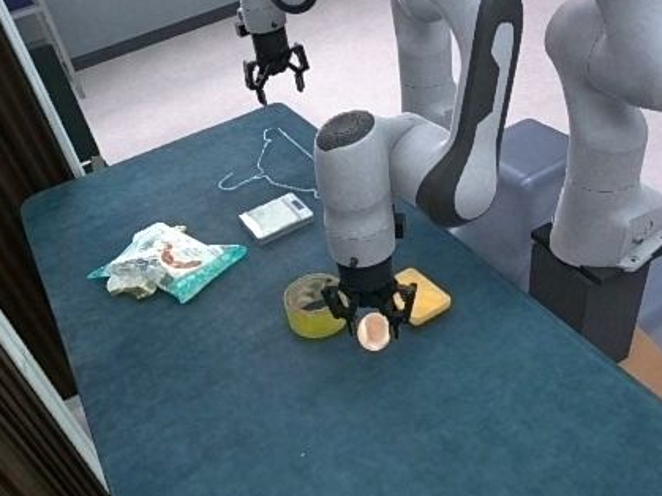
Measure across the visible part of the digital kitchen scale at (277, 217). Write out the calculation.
Actual size: about 12.9 cm
Edge pixels: (248, 231), (304, 205)
Size in pixels = sqrt((304 - 248)^2 + (231 - 205)^2) = 62 px
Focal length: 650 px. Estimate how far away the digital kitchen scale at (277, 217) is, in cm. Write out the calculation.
Distance = focal length * actual size / size in pixels = 650 * 12.9 / 62 = 135.2 cm
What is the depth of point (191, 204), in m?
1.418
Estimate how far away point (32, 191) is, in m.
1.581
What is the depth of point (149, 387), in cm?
103.7
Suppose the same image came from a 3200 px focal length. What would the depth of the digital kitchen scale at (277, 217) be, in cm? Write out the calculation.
Distance = focal length * actual size / size in pixels = 3200 * 12.9 / 62 = 665.8 cm
